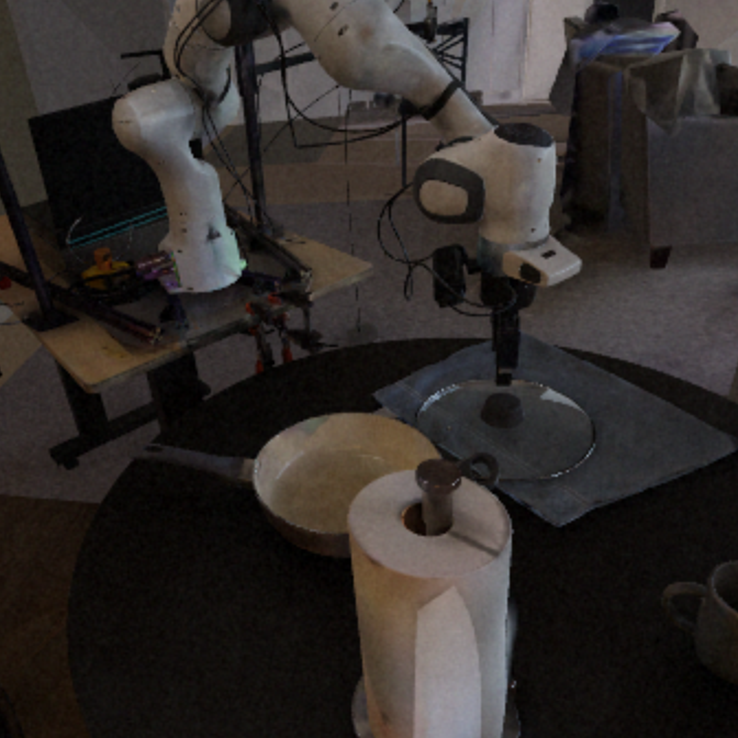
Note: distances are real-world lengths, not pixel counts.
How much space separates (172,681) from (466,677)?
37.3 cm

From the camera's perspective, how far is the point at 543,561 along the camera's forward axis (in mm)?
951

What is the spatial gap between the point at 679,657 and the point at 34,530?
6.009 ft

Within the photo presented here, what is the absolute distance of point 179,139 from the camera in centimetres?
125.8

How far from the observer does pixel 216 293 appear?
1508 mm

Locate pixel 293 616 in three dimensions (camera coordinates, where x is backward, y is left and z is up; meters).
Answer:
(-0.871, 0.099, -0.307)

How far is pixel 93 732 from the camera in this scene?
0.73 metres

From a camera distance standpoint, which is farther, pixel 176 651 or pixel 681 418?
pixel 681 418

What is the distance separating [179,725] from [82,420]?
169.6 centimetres

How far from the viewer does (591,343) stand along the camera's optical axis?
9.398ft

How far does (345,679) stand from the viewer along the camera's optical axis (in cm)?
79.7

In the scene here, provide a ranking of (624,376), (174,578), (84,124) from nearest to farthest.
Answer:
(174,578) < (624,376) < (84,124)

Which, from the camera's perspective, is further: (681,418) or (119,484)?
(681,418)

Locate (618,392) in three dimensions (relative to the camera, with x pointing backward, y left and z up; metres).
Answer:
(-1.254, -0.388, -0.041)

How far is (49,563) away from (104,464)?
454 mm

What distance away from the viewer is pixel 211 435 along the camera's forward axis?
1193 mm

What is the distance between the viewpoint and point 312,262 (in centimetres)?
163.5
